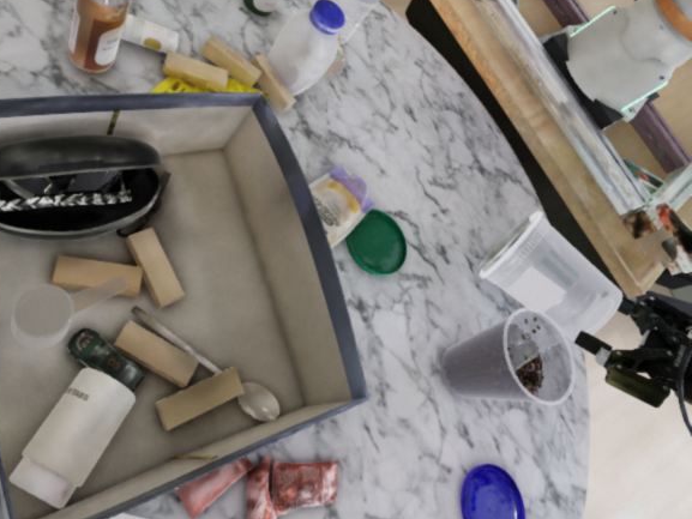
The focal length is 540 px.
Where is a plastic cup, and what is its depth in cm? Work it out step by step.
Pixel: (499, 343)
Opposite edges: (505, 400), (512, 313)
Apparent size = sqrt((512 - 505)^2 + (400 - 313)^2) = 87 px
Actual size ≈ 9.4 cm
Depth = focal length * actual size / apparent size = 540 * 9.4 / 87 = 58.3 cm
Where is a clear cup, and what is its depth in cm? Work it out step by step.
Pixel: (578, 301)
Opposite edges: (512, 245), (601, 326)
Apparent size = sqrt((601 - 512)^2 + (326 - 245)^2) = 120 px
Actual size ≈ 13.9 cm
Depth = focal length * actual size / apparent size = 540 * 13.9 / 120 = 62.5 cm
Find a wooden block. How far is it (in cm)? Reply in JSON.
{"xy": [82, 275], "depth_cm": 49.0}
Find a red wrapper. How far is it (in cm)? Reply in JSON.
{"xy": [290, 489], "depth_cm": 50.5}
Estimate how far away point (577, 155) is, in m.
0.887
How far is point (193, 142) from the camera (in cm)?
59.3
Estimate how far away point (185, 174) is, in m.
0.597
